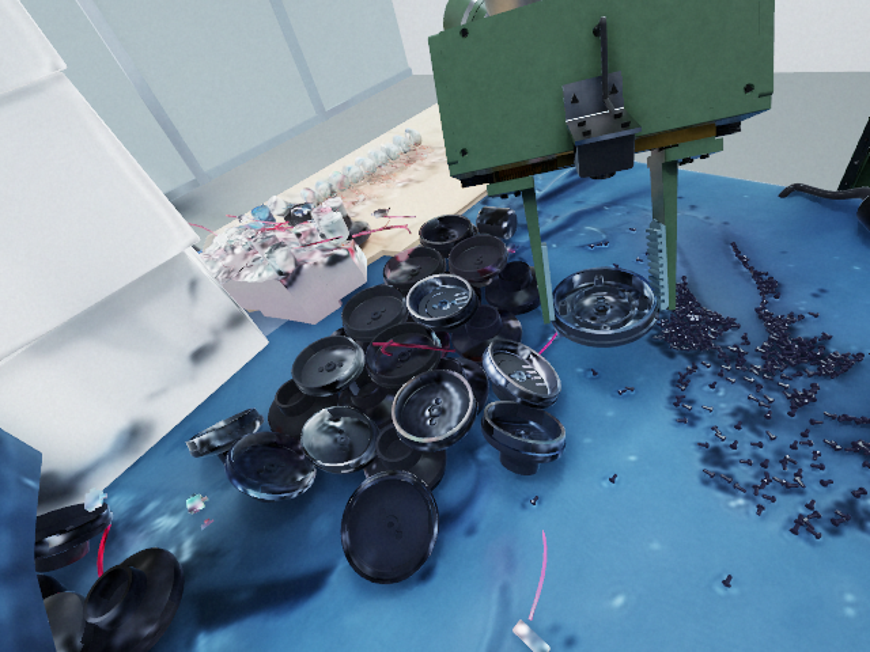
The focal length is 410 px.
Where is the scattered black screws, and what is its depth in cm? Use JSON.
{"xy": [772, 366], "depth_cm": 27.8}
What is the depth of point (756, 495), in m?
0.228
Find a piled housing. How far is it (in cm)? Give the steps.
Location: (398, 542)
Edges: (341, 527), (439, 527)
Size in the image = 439 − 341 = 98 px
Real size ≈ 5.5 cm
Distance = focal length × real size / size in the image = 410 × 5.5 / 98 = 23.0 cm
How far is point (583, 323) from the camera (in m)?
0.252
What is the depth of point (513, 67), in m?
0.209
